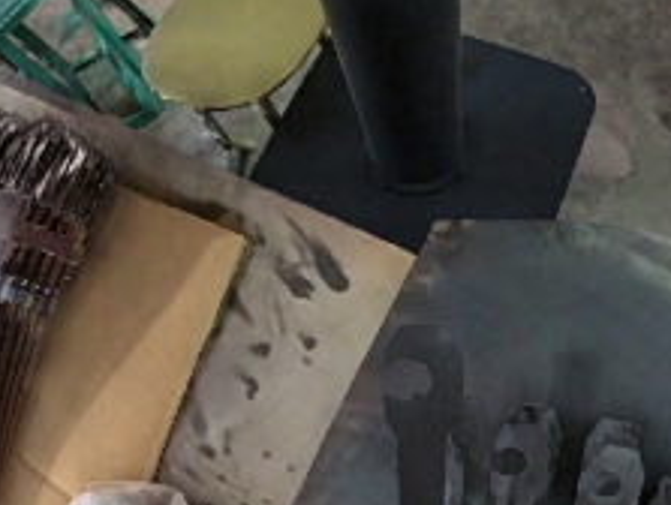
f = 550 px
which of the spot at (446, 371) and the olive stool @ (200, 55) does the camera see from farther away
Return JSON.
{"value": "olive stool @ (200, 55)"}
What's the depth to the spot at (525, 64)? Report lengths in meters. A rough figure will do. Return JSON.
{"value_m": 0.94}
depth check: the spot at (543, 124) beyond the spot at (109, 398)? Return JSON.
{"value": true}
